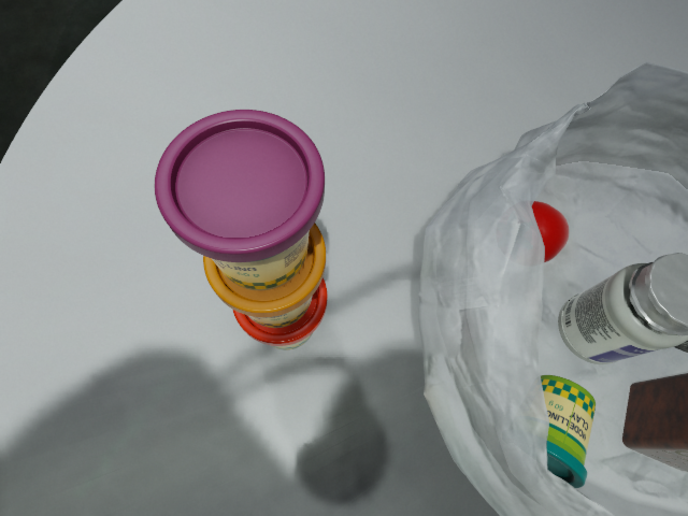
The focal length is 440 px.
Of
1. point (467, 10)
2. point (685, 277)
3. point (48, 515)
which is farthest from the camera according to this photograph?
point (467, 10)

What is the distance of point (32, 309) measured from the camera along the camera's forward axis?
0.282 m

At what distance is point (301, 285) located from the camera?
18.0 cm

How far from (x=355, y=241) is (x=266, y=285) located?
0.487 ft

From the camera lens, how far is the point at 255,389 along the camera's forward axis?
27.0 centimetres

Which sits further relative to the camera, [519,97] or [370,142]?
[519,97]

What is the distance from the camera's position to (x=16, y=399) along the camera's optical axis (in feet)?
0.858

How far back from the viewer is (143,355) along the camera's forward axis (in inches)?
10.82

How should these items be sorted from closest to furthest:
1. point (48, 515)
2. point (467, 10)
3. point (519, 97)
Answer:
point (48, 515), point (519, 97), point (467, 10)

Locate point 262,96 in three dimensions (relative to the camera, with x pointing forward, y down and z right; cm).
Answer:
(35.6, -13.0, -6.5)

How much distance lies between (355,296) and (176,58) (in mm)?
249

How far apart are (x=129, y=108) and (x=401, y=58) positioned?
0.738 feet

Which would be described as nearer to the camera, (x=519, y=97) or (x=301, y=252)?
(x=301, y=252)

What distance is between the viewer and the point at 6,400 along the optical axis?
26.1 centimetres

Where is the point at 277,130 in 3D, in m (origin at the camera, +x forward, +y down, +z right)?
(0.142, -0.041, -0.021)

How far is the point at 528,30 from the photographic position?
40.0 cm

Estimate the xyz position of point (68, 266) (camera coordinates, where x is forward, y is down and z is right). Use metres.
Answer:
(0.294, 0.005, -0.183)

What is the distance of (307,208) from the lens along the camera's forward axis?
0.130 meters

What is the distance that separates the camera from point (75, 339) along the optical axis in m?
0.276

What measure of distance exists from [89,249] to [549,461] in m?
0.310

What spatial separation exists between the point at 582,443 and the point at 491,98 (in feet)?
0.873

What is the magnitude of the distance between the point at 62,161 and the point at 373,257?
0.776 ft

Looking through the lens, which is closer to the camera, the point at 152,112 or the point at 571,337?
the point at 571,337
